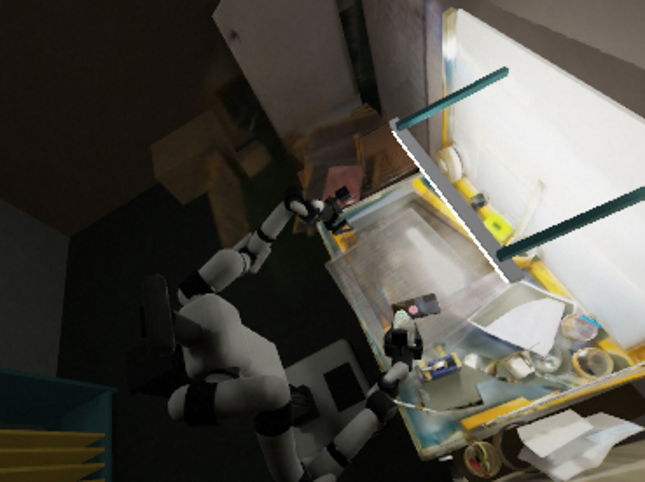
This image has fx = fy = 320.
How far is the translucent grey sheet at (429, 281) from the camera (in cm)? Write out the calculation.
True size ≈ 51.3 cm
Edges: (379, 221), (463, 321)
Apparent size = √((463 − 379)² + (321 − 221)²) = 131 px
Distance = focal length × true size ÷ apparent size = 320 × 51.3 ÷ 131 = 125.3 cm
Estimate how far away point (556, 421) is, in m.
0.762
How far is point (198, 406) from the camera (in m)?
0.646
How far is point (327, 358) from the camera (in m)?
1.672
